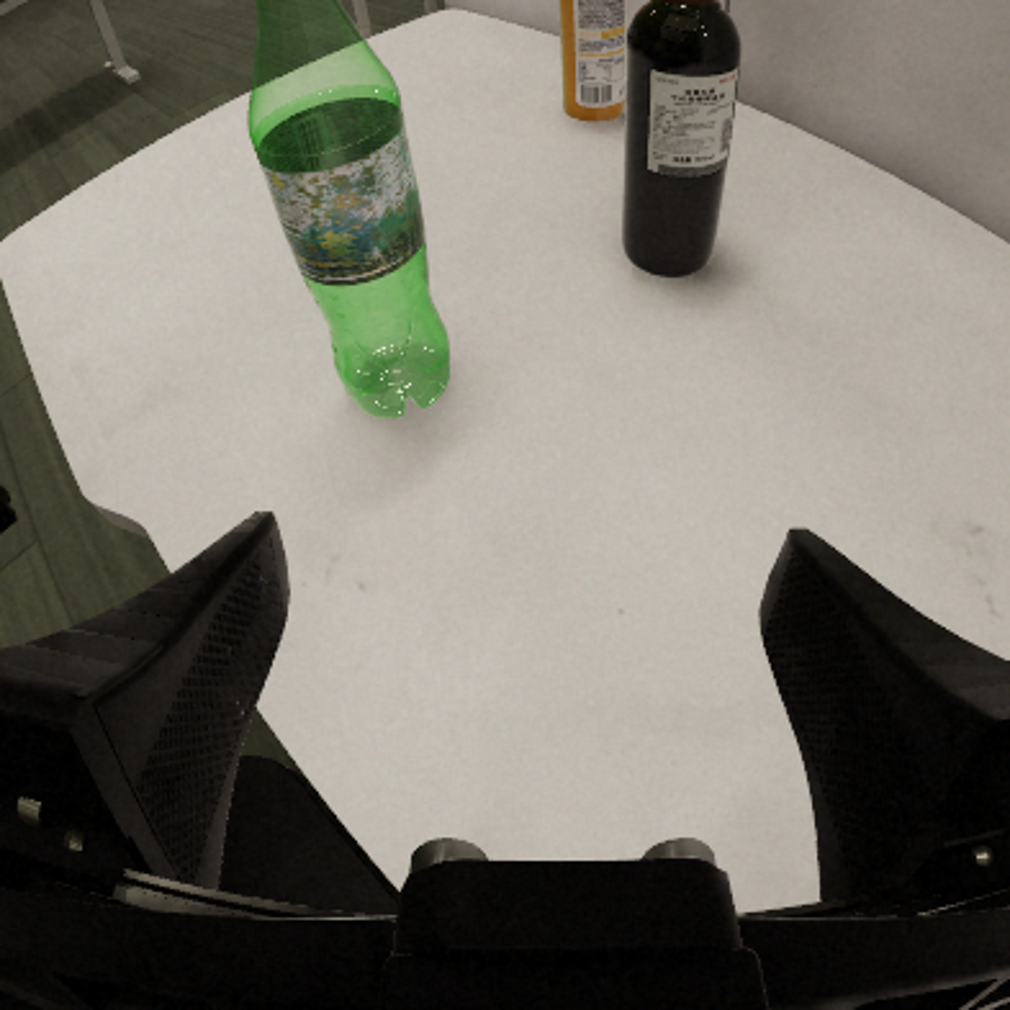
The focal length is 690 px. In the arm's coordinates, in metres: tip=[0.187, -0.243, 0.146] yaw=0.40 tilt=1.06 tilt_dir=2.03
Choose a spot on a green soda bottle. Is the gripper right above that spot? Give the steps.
Green soda bottle: at (327, 170)
Where the gripper would land: (550, 736)
Error right in the image ~ -0.077 m
Error up in the image ~ 0.160 m
Image right, in the arm's axes = (cos(yaw), sin(yaw)) = (cos(0.40), sin(0.40)) = (0.921, 0.389)
Image up, in the arm's axes = (-sin(yaw), cos(yaw)) = (-0.389, 0.921)
Move = error right * image right + error up * image up = -0.077 * (0.921, 0.389) + 0.160 * (-0.389, 0.921) = (-0.133, 0.117) m
Goal = tip + move = (0.187, -0.243) + (-0.133, 0.117) = (0.054, -0.126) m
Distance to move = sqrt((-0.133)**2 + 0.117**2) = 0.177 m
Lined up (within 0.02 m)? 0.177 >= 0.02, so no
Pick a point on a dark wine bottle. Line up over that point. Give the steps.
Dark wine bottle: at (659, 124)
Where the gripper would land: (550, 736)
Error right in the image ~ 0.061 m
Error up in the image ~ 0.271 m
Image right, in the arm's axes = (cos(yaw), sin(yaw)) = (cos(0.40), sin(0.40)) = (0.921, 0.389)
Image up, in the arm's axes = (-sin(yaw), cos(yaw)) = (-0.389, 0.921)
Move = error right * image right + error up * image up = 0.061 * (0.921, 0.389) + 0.271 * (-0.389, 0.921) = (-0.049, 0.273) m
Goal = tip + move = (0.187, -0.243) + (-0.049, 0.273) = (0.138, 0.030) m
Distance to move = sqrt((-0.049)**2 + 0.273**2) = 0.277 m
Lined up to begin with (within 0.02 m)? 0.277 >= 0.02, so no
